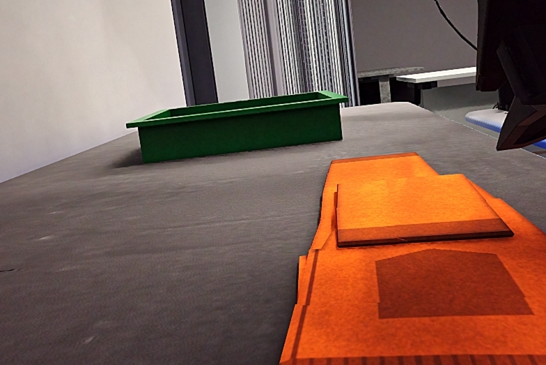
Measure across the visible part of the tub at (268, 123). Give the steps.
Physical size ≈ 33.1 cm
Opposite edges: (139, 138), (339, 114)
Size in the image = sqrt((339 - 139)^2 + (138 - 114)^2) = 201 px
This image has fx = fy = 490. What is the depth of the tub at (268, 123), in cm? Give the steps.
Depth = focal length * physical size / size in the image = 490 * 33.1 / 201 = 80.7 cm
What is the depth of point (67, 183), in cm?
71.6
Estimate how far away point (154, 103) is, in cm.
161.5
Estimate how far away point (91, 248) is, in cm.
41.0
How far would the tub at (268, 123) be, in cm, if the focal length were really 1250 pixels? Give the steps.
Depth = focal length * physical size / size in the image = 1250 * 33.1 / 201 = 205.8 cm
